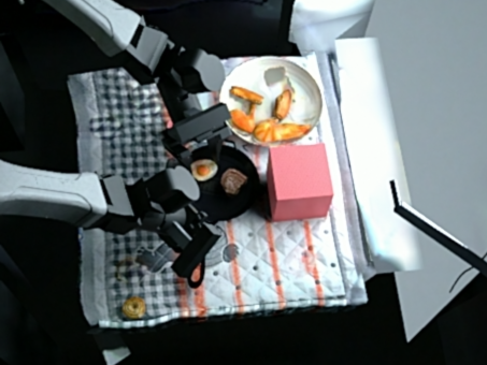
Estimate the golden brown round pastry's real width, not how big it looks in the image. 0.04 m
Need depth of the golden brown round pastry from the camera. It's 1.27 m away.
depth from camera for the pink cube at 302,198 About 1.27 m.
